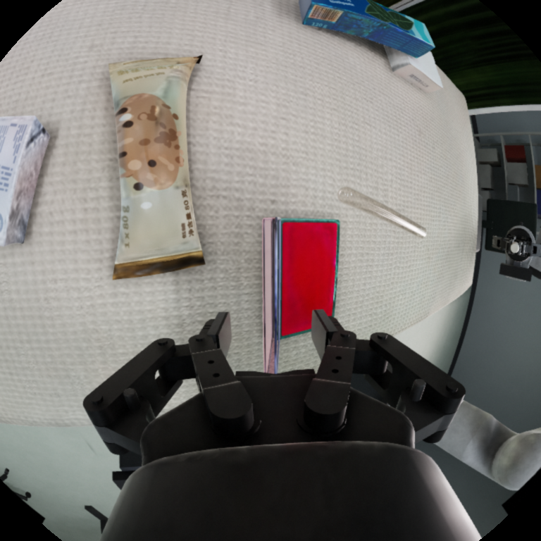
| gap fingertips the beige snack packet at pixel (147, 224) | 10.9 centimeters |
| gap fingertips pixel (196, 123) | 17.4 centimeters |
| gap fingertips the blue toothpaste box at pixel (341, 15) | 35.6 centimeters |
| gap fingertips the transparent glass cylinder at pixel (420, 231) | 29.0 centimeters |
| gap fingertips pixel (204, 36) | 27.4 centimeters |
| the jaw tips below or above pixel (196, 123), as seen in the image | below |
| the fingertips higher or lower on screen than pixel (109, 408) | higher |
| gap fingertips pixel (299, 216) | 12.1 centimeters |
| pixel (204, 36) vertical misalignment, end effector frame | up: 26.3 centimeters |
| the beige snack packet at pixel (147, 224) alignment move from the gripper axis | left: 8.4 centimeters / up: 6.9 centimeters |
